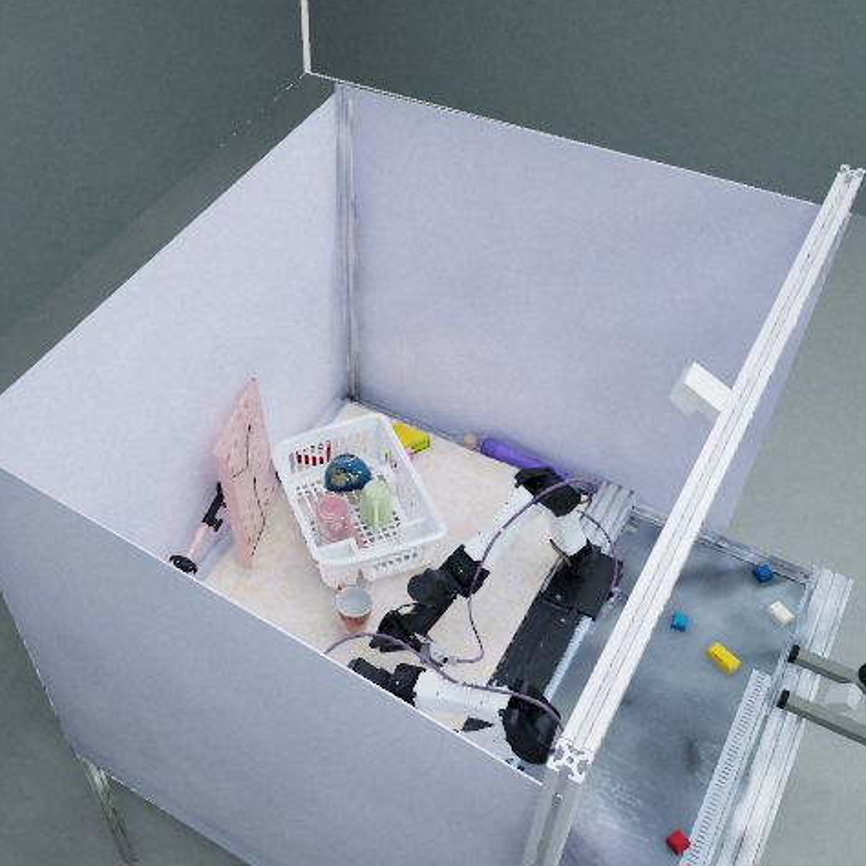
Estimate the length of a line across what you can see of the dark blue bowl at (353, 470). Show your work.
Actual size: about 11.5 cm
Opposite edges: (325, 472), (370, 472)
Apparent size = 370 - 325 = 45 px
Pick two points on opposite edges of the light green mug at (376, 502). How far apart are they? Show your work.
Actual size: about 12.7 cm
Opposite edges: (376, 480), (376, 533)
Apparent size = 533 - 480 = 53 px
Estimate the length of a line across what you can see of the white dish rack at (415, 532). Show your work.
Actual size: about 41.9 cm
Opposite edges: (330, 424), (392, 575)
Apparent size = sqrt((392 - 330)^2 + (575 - 424)^2) = 163 px
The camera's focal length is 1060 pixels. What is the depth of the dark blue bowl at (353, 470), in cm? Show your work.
Depth = focal length * actual size / apparent size = 1060 * 11.5 / 45 = 270.9 cm
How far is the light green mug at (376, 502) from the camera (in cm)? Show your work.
Depth = focal length * actual size / apparent size = 1060 * 12.7 / 53 = 254.0 cm
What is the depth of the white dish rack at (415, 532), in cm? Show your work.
Depth = focal length * actual size / apparent size = 1060 * 41.9 / 163 = 272.5 cm
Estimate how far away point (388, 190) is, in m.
2.480
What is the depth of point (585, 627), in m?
2.432
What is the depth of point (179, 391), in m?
2.250
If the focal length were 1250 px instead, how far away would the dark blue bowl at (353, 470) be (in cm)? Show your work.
Depth = focal length * actual size / apparent size = 1250 * 11.5 / 45 = 319.4 cm
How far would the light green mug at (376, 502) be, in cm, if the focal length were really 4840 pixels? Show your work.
Depth = focal length * actual size / apparent size = 4840 * 12.7 / 53 = 1159.8 cm
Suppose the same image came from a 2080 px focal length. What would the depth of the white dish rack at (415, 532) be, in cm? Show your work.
Depth = focal length * actual size / apparent size = 2080 * 41.9 / 163 = 534.7 cm
